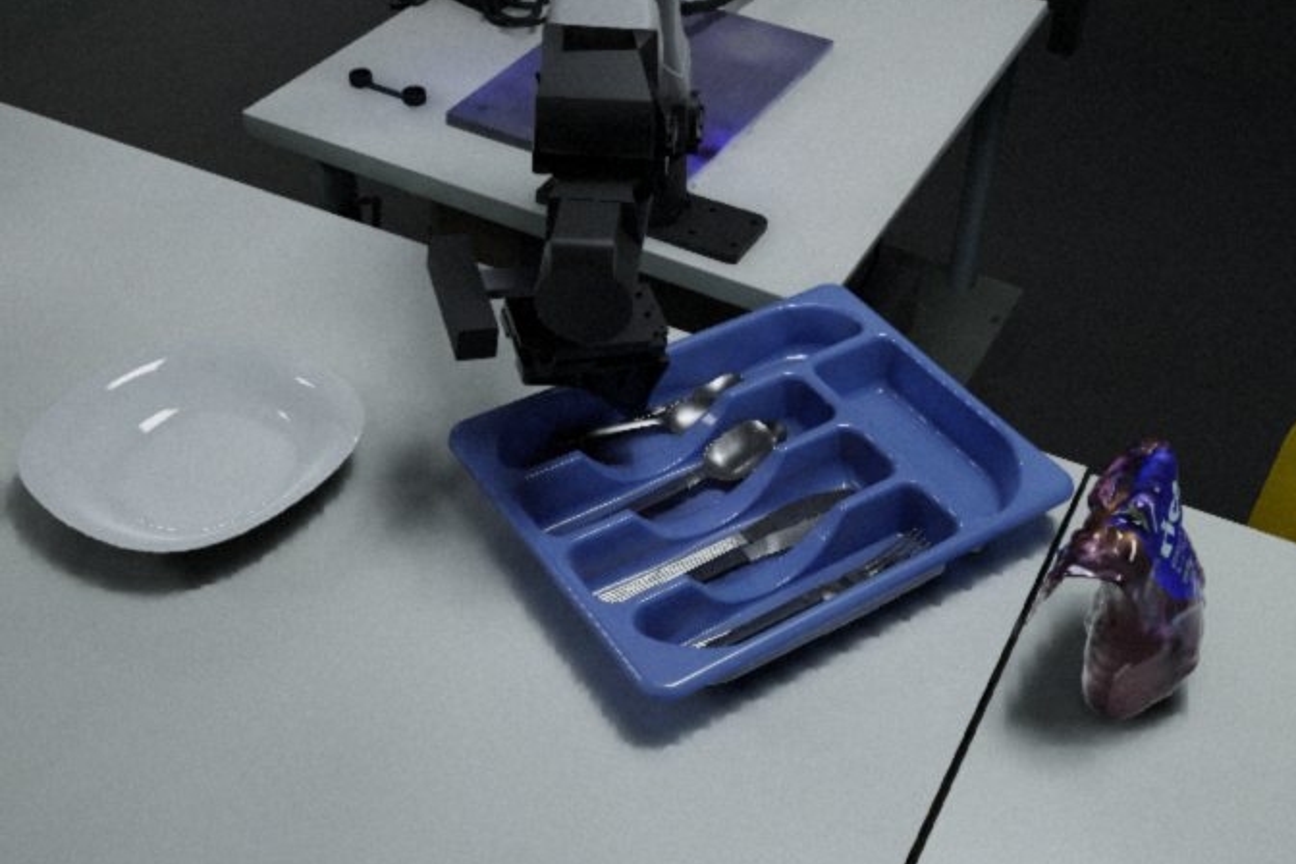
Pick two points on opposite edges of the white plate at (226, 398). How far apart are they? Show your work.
Actual span ≈ 21.2 cm
Edge pixels: (50, 512), (331, 371)
Span in the image = √((331 - 50)² + (512 - 371)²) = 314 px
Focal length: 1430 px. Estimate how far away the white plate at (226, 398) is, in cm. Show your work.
Depth = focal length × actual span / span in the image = 1430 × 21.2 / 314 = 96.5 cm
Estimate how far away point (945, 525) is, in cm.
96.0
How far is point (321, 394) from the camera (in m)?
1.038
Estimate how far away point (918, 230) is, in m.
2.627
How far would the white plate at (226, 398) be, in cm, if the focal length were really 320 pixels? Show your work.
Depth = focal length × actual span / span in the image = 320 × 21.2 / 314 = 21.6 cm
